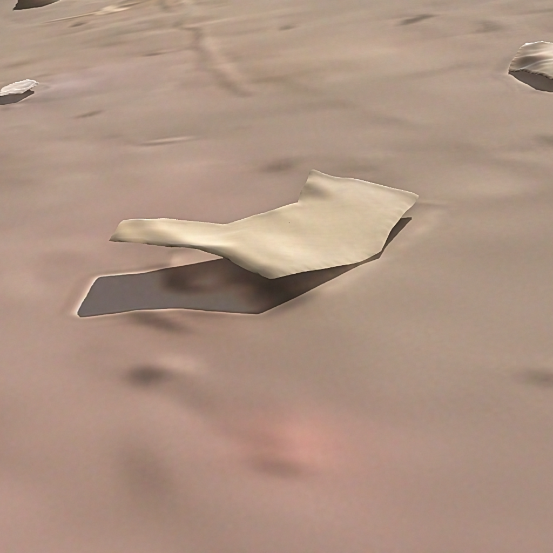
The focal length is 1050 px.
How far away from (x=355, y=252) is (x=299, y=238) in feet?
0.075

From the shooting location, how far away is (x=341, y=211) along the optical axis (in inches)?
16.41

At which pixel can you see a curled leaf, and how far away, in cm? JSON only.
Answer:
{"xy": [327, 232], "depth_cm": 40.8}

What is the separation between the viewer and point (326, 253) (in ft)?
1.303

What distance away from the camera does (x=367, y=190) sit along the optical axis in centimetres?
42.6

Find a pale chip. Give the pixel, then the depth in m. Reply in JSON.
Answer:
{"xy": [16, 86], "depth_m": 0.668}

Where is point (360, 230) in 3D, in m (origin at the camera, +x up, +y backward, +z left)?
(0.018, -0.407, -0.032)

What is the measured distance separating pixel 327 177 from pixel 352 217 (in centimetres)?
3.2

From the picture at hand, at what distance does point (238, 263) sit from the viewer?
0.388m

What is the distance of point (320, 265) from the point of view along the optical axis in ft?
1.273

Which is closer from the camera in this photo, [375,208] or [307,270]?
[307,270]

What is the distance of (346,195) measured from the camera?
1.391ft

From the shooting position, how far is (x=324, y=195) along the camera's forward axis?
1.402 ft

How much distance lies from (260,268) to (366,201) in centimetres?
6.1

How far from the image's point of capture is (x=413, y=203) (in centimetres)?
42.0

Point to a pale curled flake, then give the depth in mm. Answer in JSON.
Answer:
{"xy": [542, 56], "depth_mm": 545}

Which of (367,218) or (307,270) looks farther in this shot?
(367,218)

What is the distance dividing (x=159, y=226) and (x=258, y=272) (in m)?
0.058

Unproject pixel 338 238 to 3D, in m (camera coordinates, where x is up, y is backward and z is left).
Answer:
(0.015, -0.404, -0.024)
